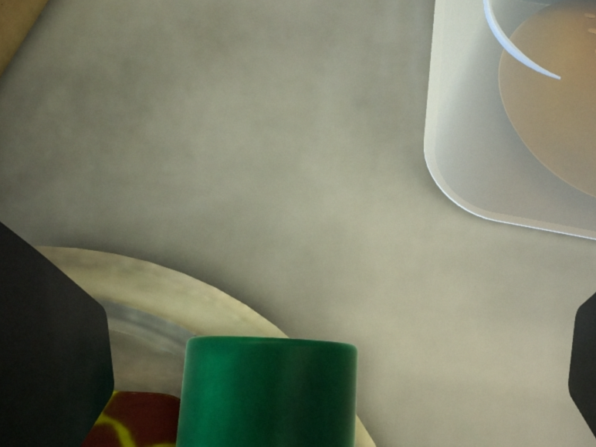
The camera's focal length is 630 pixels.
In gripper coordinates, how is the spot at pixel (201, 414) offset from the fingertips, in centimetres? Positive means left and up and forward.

(+2.2, -1.9, +1.3)

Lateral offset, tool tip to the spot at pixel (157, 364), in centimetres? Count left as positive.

+3.7

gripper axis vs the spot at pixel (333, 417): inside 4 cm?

yes

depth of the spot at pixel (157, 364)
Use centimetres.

12.7

